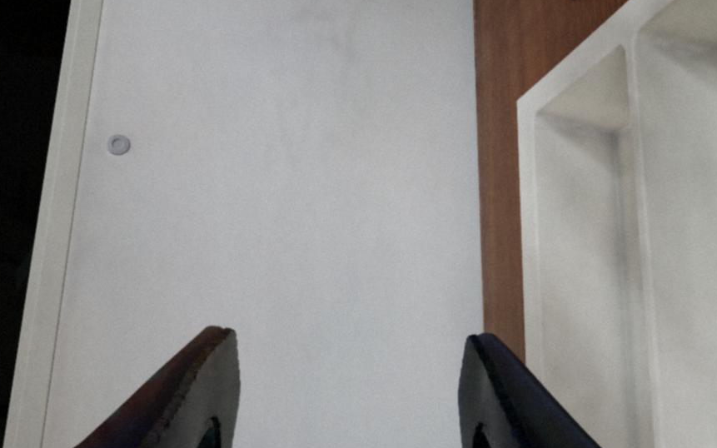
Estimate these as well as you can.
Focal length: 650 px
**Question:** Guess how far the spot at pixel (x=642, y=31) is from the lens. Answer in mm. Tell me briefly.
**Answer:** 293 mm.

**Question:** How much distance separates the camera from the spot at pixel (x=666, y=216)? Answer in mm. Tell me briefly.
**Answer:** Maybe 278 mm.

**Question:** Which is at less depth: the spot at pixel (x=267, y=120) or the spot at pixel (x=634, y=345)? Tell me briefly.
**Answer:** The spot at pixel (x=634, y=345), it seems.

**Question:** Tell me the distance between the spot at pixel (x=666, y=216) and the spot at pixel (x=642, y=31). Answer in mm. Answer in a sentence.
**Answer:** They're about 86 mm apart.

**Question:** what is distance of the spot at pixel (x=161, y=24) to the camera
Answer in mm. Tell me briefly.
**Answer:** 603 mm.

